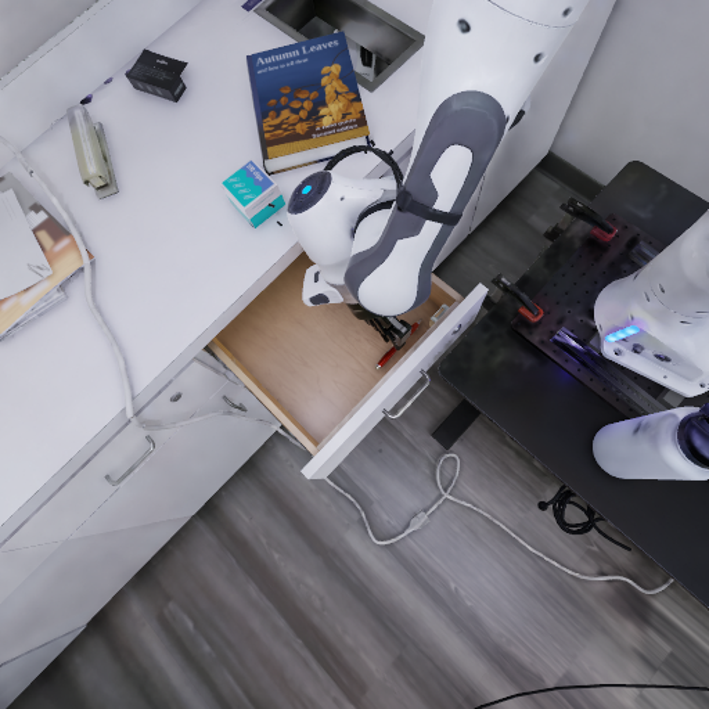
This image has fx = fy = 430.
Out of the white cable at pixel 418,521 and the magazine at pixel 47,236, closest to the camera is the magazine.
Looking at the cabinet door at pixel 38,659 and the dark blue book at pixel 288,90, what sits nearer the lens is the dark blue book.
Of the point at 459,281 and the white bottle at pixel 616,442, the camera is closer to the white bottle at pixel 616,442.
